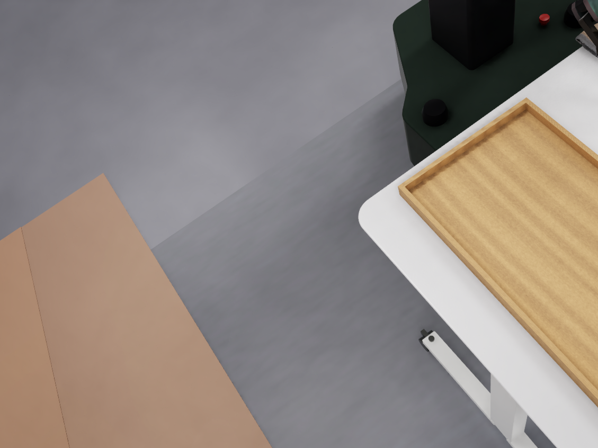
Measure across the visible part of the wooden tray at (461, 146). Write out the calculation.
True size ≈ 24.3 cm
Opposite edges: (405, 186), (525, 103)
Apparent size = √((525 − 405)² + (186 − 103)²) = 146 px
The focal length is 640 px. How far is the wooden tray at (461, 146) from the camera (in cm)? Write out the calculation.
Depth = focal length × true size ÷ apparent size = 640 × 24.3 ÷ 146 = 106.5 cm
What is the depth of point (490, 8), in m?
1.583
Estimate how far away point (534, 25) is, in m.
1.750
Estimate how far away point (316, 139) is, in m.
2.147
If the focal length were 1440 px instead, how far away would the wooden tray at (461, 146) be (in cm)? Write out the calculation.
Depth = focal length × true size ÷ apparent size = 1440 × 24.3 ÷ 146 = 239.7 cm
